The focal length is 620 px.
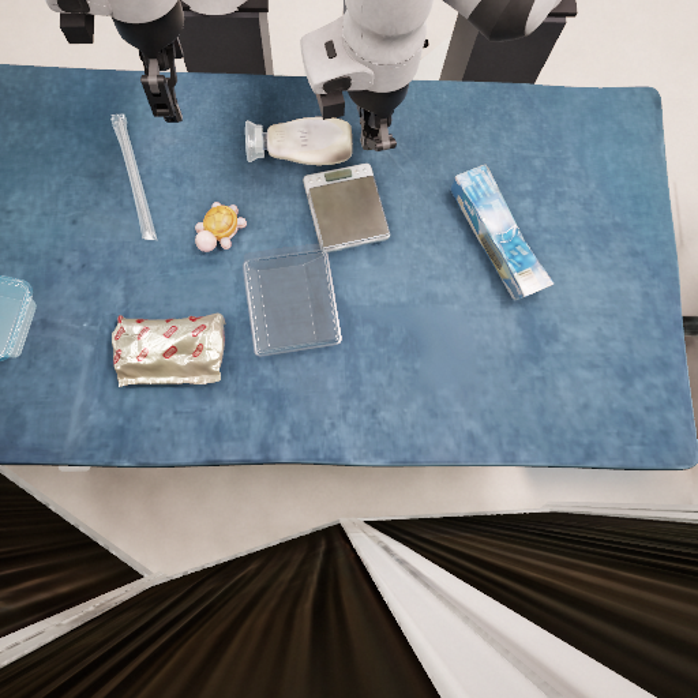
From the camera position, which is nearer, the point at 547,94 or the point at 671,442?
the point at 671,442

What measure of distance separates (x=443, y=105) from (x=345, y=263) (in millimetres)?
305

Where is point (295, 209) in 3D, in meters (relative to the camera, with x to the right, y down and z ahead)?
(-0.079, -0.206, 0.922)

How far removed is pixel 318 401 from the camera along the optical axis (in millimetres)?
859

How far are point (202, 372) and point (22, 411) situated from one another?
0.809 feet

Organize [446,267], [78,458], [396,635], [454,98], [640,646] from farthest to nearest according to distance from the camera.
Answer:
[454,98] → [446,267] → [78,458] → [396,635] → [640,646]

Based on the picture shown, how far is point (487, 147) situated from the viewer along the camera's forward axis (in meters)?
0.960

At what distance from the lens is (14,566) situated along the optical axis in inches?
39.70

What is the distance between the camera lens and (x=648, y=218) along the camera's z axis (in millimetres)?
945

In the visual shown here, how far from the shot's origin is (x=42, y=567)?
1079 millimetres

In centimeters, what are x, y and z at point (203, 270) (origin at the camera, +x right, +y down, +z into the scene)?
(-20.8, -11.2, 89.5)

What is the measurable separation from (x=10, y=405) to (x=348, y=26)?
25.24 inches

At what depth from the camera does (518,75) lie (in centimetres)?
114.9

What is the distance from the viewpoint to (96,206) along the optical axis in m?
0.909

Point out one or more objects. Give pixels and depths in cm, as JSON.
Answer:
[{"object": "blue long package", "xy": [465, 190], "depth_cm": 88.9}, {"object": "clear wrapped straw", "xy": [131, 164], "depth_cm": 91.4}, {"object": "beige bottle", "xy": [307, 142], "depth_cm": 89.6}, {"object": "clear plastic container", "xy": [281, 296], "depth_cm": 85.9}, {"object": "silver kitchen scale", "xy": [340, 194], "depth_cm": 91.1}, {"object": "gold wrapped package", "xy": [138, 360], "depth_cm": 82.7}]

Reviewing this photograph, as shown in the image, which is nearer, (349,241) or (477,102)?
(349,241)

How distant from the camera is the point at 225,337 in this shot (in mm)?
874

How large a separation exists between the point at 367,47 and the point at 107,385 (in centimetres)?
54.3
